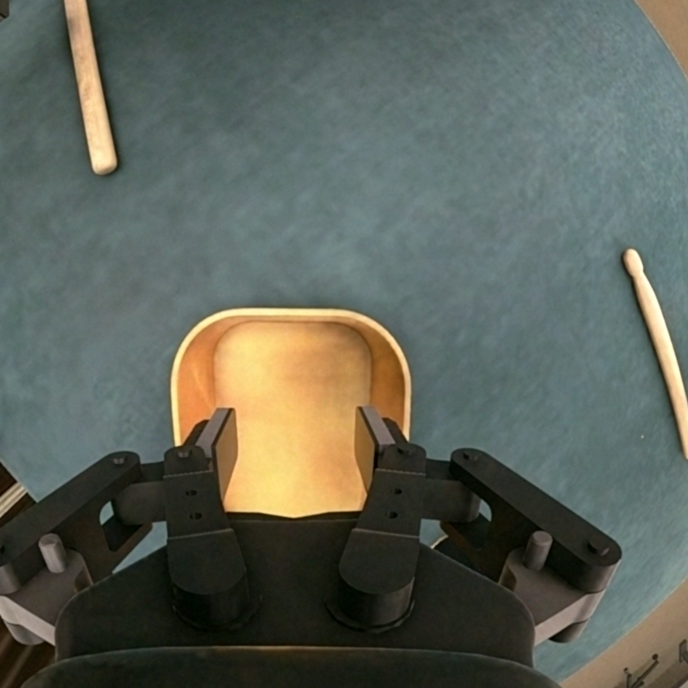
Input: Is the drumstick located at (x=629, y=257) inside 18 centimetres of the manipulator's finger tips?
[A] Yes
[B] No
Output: B
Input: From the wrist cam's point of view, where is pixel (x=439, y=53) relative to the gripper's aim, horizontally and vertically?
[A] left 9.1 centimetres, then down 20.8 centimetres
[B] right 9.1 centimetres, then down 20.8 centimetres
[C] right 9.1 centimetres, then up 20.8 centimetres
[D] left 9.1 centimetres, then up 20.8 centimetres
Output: C
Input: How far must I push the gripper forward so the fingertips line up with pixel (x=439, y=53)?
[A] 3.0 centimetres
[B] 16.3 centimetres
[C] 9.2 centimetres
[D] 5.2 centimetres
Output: C
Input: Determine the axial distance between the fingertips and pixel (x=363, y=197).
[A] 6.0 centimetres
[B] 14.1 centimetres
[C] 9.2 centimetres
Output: C
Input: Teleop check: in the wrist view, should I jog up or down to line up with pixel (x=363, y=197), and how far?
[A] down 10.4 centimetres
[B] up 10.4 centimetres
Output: B
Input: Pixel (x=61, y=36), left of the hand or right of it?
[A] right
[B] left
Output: B
